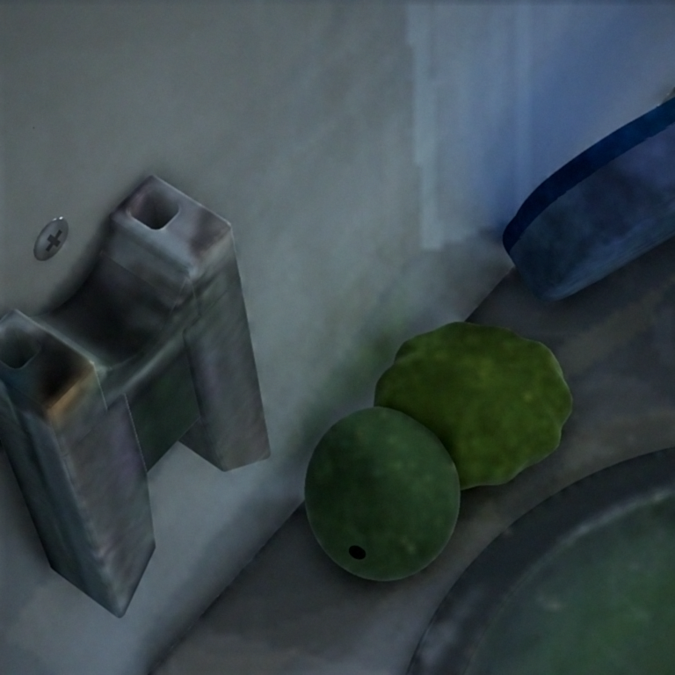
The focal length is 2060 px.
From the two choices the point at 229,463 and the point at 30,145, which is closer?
the point at 30,145

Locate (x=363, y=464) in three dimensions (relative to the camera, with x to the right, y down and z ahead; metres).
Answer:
(0.005, 0.027, 0.435)

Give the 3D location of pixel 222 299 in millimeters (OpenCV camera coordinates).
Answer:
(-19, -6, 344)

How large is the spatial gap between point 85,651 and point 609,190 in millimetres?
146

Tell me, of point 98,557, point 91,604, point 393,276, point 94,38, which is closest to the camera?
point 94,38

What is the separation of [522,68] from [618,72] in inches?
2.20

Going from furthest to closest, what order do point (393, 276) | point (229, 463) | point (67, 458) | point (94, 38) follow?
point (393, 276), point (229, 463), point (67, 458), point (94, 38)

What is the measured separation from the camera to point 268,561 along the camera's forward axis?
0.462 meters

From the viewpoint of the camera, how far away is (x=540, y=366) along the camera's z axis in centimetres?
45.1

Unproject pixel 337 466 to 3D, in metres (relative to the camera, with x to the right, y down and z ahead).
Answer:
(0.000, 0.027, 0.438)

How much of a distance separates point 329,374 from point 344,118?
7.6cm

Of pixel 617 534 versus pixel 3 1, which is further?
pixel 617 534

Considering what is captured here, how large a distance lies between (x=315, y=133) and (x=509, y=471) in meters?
0.106

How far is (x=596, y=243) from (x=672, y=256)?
0.206ft

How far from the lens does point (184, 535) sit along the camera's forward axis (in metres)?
0.427

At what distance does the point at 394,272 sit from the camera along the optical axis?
0.445 metres

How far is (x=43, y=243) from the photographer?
323mm

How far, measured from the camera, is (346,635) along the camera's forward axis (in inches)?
17.76

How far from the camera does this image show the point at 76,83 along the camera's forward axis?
308mm

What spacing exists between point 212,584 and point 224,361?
11.0 centimetres

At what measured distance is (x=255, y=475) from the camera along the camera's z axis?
441mm

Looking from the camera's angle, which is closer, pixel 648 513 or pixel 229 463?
pixel 229 463

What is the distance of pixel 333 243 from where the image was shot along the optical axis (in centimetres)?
41.2
